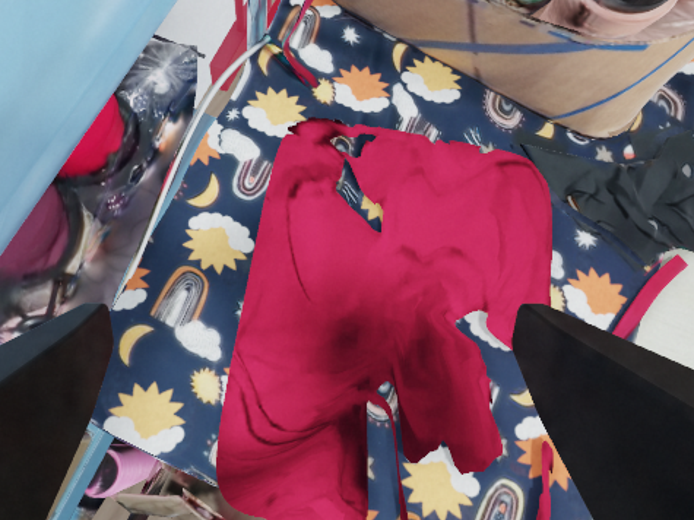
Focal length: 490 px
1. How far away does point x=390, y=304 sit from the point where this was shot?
32.1cm.
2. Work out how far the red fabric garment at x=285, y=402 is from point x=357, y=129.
19.1cm.
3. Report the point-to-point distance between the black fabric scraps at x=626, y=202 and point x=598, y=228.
2.5cm.
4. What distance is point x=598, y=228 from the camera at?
37.1cm.
